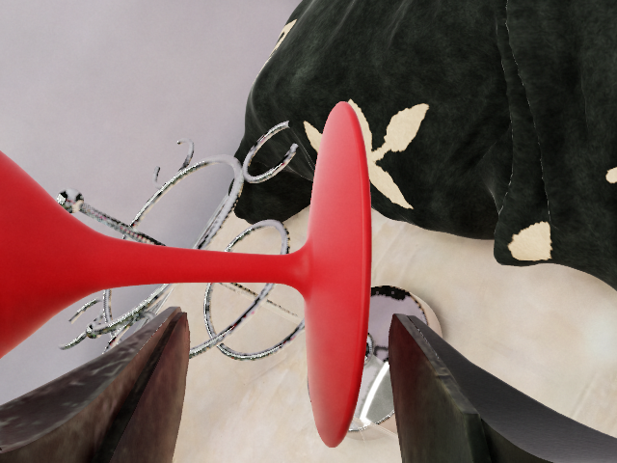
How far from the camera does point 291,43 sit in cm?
55.4

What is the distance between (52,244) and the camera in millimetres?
123

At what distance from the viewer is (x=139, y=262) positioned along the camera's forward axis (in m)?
0.130

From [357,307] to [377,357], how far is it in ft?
1.370

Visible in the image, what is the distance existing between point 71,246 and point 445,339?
0.421 meters

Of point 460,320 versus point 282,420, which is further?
point 282,420

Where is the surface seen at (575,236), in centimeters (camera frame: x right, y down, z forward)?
(15.9, 0.3, 34.9)

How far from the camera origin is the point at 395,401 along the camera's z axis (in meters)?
0.142

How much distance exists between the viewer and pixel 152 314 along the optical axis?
329mm

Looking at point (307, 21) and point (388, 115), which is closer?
point (388, 115)

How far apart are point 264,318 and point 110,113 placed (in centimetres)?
39.5

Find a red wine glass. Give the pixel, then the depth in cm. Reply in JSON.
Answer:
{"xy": [340, 240], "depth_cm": 11.3}

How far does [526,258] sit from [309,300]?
29.2 centimetres

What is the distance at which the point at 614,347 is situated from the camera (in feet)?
1.312

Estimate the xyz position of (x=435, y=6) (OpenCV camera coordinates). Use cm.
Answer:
(8.8, -15.7, 40.7)

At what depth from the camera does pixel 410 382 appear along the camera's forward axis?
0.126 m

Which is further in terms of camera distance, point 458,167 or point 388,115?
point 388,115

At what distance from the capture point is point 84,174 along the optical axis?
85.8 centimetres
